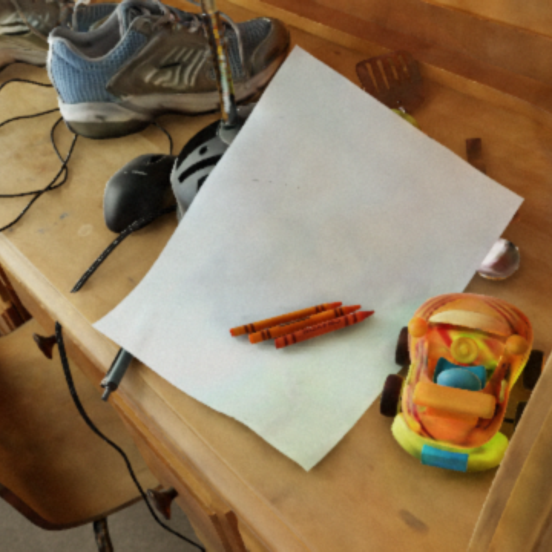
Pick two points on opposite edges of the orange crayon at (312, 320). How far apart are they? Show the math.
Real span ≈ 8.6 cm
Edge pixels: (250, 339), (360, 306)
Apparent span = sqrt((360 - 250)^2 + (339 - 306)^2) = 115 px
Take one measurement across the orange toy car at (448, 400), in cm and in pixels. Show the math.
Real span ≈ 11.7 cm
Edge pixels: (421, 460), (495, 297)
Apparent span = sqrt((495 - 421)^2 + (460 - 297)^2) = 179 px
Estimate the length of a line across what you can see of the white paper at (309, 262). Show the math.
Real span ≈ 26.4 cm
Edge pixels: (206, 404), (411, 124)
Apparent span = sqrt((411 - 206)^2 + (404 - 124)^2) = 347 px
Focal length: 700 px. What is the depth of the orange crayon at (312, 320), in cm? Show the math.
Depth = focal length * real span / apparent span = 700 * 8.6 / 115 = 52.3 cm
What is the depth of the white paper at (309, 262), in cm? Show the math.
Depth = focal length * real span / apparent span = 700 * 26.4 / 347 = 53.3 cm
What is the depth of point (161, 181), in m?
0.646
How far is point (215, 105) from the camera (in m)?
0.762
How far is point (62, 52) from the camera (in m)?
0.697
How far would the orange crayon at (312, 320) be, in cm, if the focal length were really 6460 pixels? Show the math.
Depth = focal length * real span / apparent span = 6460 * 8.6 / 115 = 483.1 cm
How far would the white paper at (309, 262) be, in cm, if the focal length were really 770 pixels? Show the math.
Depth = focal length * real span / apparent span = 770 * 26.4 / 347 = 58.6 cm
